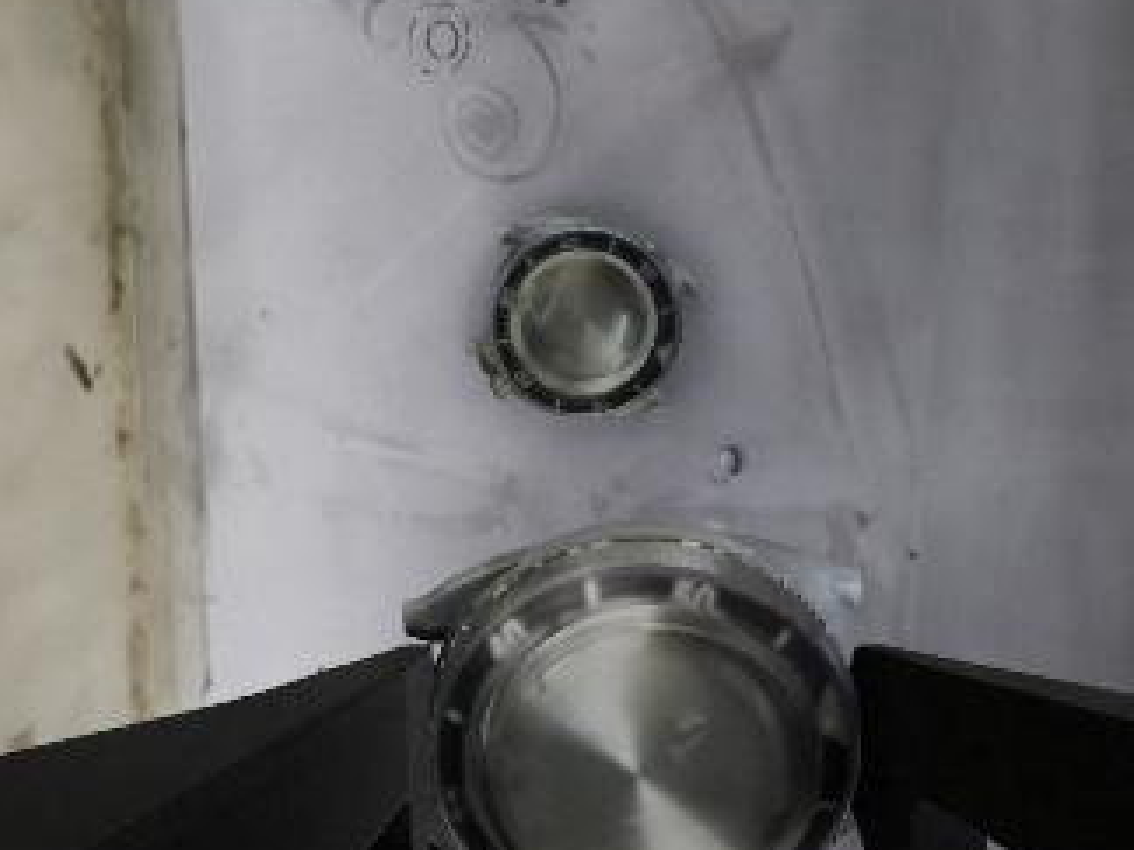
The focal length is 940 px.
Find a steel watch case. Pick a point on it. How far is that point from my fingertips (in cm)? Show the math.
Where the fingertips would meet: at (640, 712), depth ≈ 8.6 cm
Steel watch case: at (670, 666), depth ≈ 7.8 cm
Ahead = object depth - fingertip depth = 7.8 - 8.6 = -0.8 cm
Right of the fingertips ≈ 0.2 cm
Down from the fingertips ≈ -0.7 cm
Straight-line distance = √(ahead² + right² + down²) = √((-0.8)² + 0.2² + (-0.7)²) = 1.1 cm
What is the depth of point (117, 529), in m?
0.186
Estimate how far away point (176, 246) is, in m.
0.193
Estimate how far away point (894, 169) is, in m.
0.191
